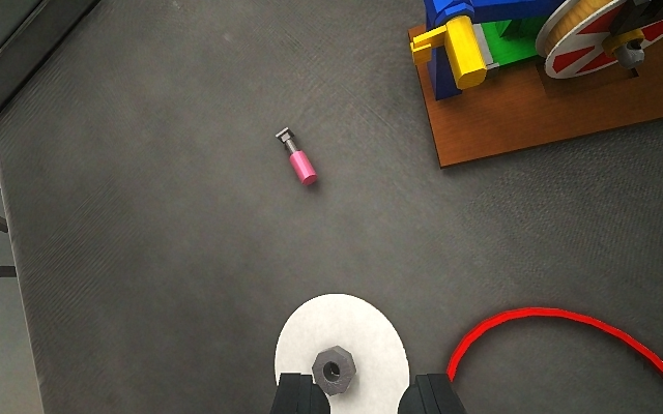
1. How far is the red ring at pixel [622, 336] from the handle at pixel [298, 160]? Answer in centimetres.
Around 24.1 cm.
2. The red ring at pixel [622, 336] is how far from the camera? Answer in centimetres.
Around 16.2 cm.
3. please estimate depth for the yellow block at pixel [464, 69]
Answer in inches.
5.9 in or so.
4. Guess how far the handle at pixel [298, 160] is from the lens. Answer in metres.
It's 0.252 m away.
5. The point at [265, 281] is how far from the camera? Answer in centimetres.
Approximately 25.3 cm.
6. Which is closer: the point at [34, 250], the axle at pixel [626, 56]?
The axle at pixel [626, 56] is nearer the lens.
